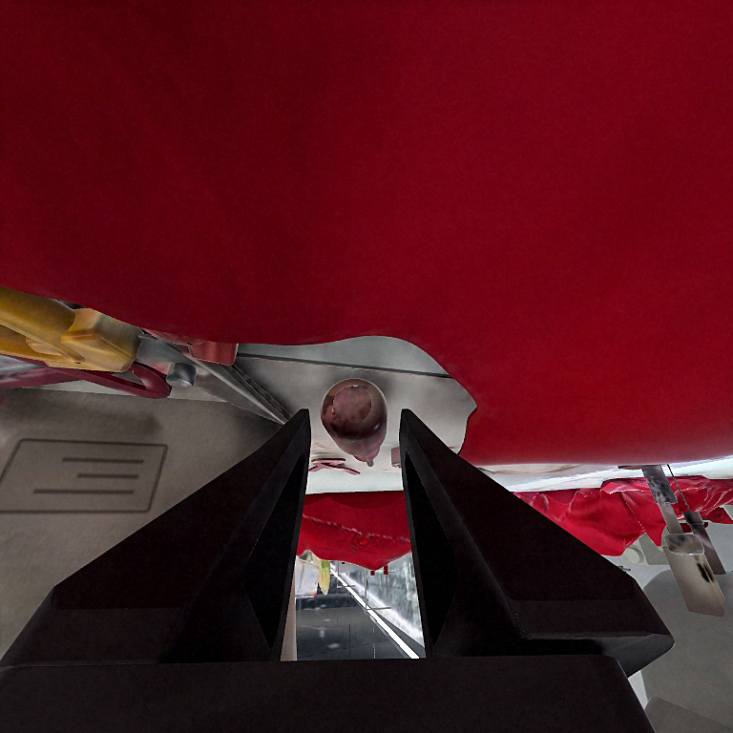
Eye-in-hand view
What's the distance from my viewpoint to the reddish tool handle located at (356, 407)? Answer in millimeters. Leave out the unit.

95

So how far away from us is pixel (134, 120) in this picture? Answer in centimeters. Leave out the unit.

3.2

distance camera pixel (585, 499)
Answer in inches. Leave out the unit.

15.1

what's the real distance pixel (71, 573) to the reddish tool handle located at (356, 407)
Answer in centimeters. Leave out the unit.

9.7

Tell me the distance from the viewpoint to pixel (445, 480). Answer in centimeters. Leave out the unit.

6.5

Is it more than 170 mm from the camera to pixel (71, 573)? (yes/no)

No.

